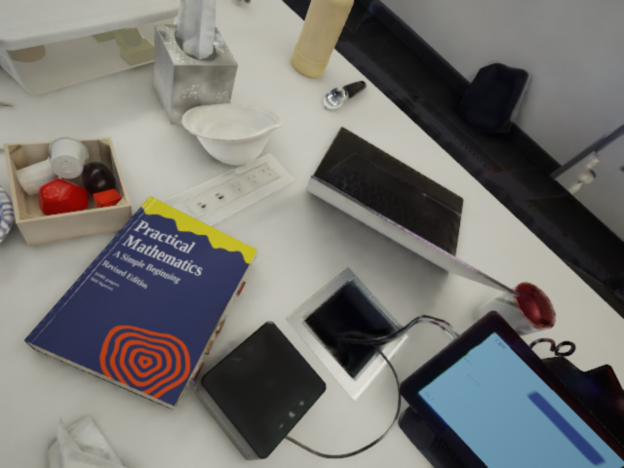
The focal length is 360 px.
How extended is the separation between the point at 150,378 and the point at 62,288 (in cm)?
18.3

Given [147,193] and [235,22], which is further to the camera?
[235,22]

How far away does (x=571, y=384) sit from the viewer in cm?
59.8

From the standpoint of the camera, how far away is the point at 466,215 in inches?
33.89

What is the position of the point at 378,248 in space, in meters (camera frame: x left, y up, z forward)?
(-0.132, -0.028, 0.712)

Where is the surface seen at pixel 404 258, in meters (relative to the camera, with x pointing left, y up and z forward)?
(-0.185, -0.050, 0.721)

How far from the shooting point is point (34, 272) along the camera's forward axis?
47.8cm

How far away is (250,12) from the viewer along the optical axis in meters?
0.98

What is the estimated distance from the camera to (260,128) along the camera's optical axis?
0.73m

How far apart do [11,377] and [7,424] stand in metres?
0.05

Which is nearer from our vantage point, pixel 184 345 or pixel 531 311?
pixel 184 345

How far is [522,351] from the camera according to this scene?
0.47 meters

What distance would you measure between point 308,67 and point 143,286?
674 millimetres

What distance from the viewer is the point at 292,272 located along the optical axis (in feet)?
2.02

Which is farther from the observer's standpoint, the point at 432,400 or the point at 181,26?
the point at 181,26

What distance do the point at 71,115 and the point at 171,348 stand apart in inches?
17.92

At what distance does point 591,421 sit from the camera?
0.45 metres

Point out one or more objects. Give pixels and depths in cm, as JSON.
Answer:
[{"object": "white bowl", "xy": [214, 127], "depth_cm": 71.2}, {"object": "black-handled utensil", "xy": [340, 96], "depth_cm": 88.7}, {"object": "laptop", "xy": [426, 218], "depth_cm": 78.3}, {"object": "grey tissue box", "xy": [185, 56], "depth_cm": 60.2}, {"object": "black square box", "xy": [257, 382], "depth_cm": 44.2}, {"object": "blue book", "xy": [139, 319], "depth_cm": 45.3}]
